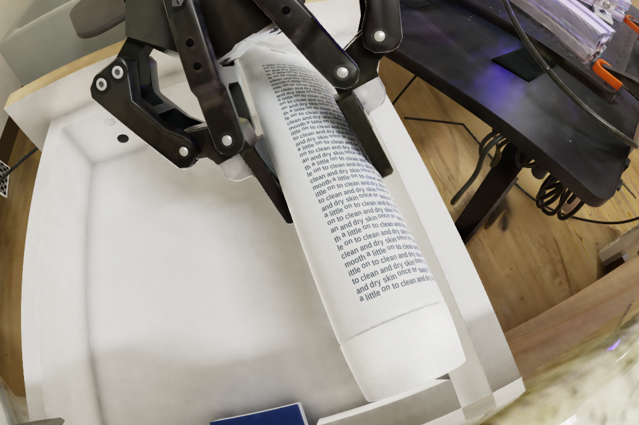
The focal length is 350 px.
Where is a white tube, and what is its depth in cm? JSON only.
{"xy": [351, 275], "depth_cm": 10.2}
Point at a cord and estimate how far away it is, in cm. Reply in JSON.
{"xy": [561, 84], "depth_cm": 24.1}
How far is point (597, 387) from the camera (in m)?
0.061
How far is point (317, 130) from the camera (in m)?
0.131
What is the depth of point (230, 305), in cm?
18.6
